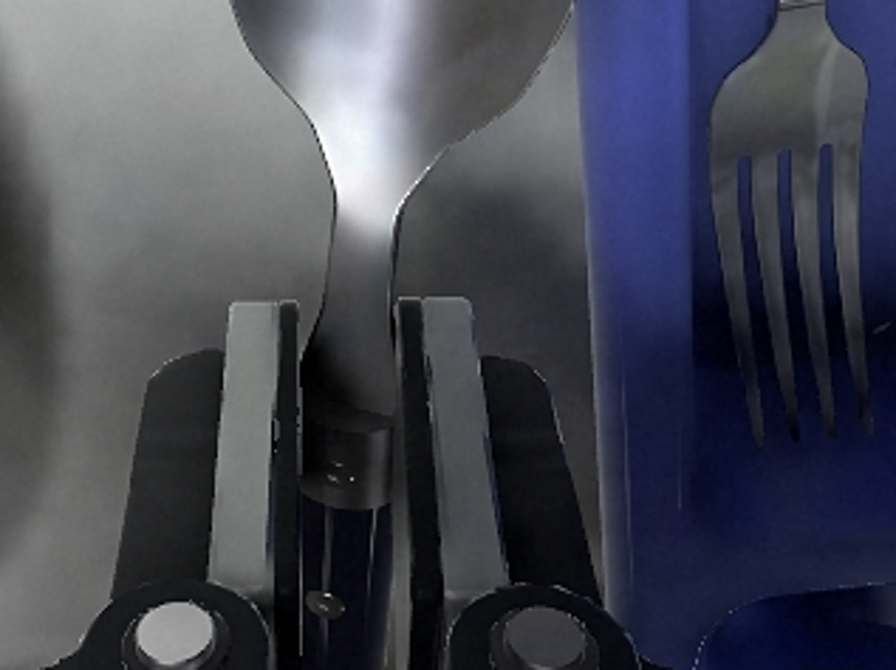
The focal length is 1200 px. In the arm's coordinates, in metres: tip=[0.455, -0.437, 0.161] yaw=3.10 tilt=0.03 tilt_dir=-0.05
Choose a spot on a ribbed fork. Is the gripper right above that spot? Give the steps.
Ribbed fork: at (790, 69)
Where the gripper would land: (355, 31)
Error right in the image ≈ 0.069 m
Error up in the image ≈ -0.002 m
Image right, in the arm's axes = (cos(yaw), sin(yaw)) = (cos(3.10), sin(3.10)) = (-0.999, 0.042)
Image up, in the arm's axes = (-sin(yaw), cos(yaw)) = (-0.042, -0.999)
Move = error right × image right + error up × image up = 0.069 × (-0.999, 0.042) + (-0.002) × (-0.042, -0.999) = (-0.069, 0.005) m
Target = tip + move = (0.455, -0.437) + (-0.069, 0.005) = (0.386, -0.432) m
Length of the move = √((-0.069)² + 0.005²) = 0.069 m
Lined up (within 0.02 m)? 0.069 ≥ 0.02, so no
